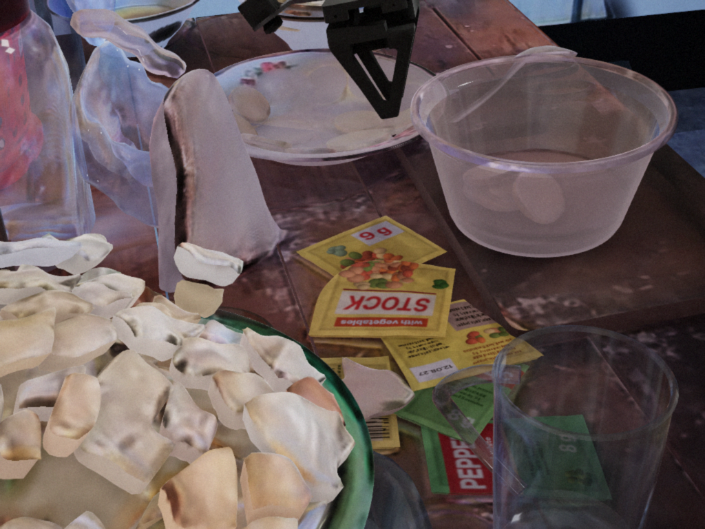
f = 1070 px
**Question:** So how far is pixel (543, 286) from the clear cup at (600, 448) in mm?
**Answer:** 274 millimeters.

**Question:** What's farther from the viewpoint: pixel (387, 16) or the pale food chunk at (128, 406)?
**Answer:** Pixel (387, 16).

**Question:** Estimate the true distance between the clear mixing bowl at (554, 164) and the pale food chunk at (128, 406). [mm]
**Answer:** 341 millimeters.

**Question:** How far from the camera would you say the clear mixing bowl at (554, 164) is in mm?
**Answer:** 654 millimeters.

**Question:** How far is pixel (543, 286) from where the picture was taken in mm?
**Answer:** 698 millimeters.

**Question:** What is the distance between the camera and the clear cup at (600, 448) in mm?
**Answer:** 432 millimeters.

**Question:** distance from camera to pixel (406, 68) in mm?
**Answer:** 839 millimeters.

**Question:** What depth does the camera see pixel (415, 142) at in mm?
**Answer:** 880 millimeters.

